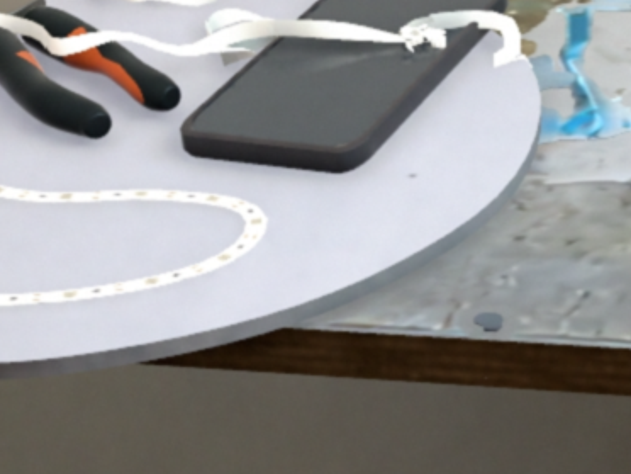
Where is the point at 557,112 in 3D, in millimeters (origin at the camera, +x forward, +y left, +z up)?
(1081, -97, 50)

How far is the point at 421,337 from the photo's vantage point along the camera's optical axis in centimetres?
93.4

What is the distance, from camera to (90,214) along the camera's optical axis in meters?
1.02

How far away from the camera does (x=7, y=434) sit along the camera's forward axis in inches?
85.86

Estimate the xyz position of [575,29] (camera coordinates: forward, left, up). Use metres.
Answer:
(1.152, -0.112, 0.089)

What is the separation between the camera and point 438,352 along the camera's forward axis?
0.94m

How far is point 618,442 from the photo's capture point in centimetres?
201.8

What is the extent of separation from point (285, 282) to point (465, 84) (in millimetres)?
173

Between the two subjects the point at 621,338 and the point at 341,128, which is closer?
the point at 621,338

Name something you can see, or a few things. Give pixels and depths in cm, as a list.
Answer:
- black smartphone [319, 109]: 106.4 cm

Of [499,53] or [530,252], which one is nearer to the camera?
[530,252]

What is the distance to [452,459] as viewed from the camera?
81.45 inches

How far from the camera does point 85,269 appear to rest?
0.98 metres

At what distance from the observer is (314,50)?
1116 millimetres

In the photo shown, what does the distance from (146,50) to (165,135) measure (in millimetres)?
88

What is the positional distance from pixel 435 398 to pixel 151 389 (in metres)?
0.23

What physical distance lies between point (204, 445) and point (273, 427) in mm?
64
